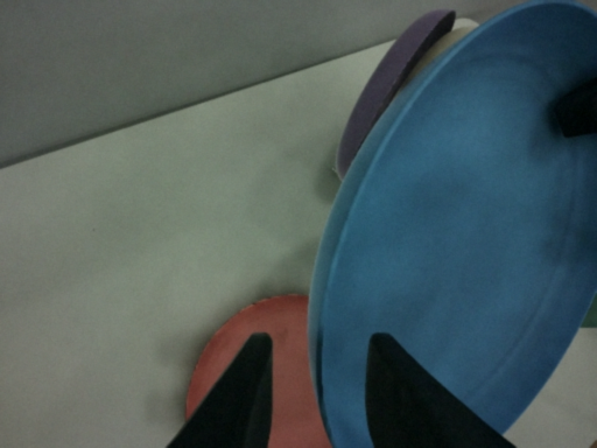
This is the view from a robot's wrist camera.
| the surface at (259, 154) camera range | 429 millimetres |
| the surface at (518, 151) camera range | 155 millimetres |
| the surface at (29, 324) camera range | 318 millimetres |
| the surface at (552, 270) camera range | 195 millimetres |
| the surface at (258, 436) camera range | 65 millimetres |
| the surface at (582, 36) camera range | 122 millimetres |
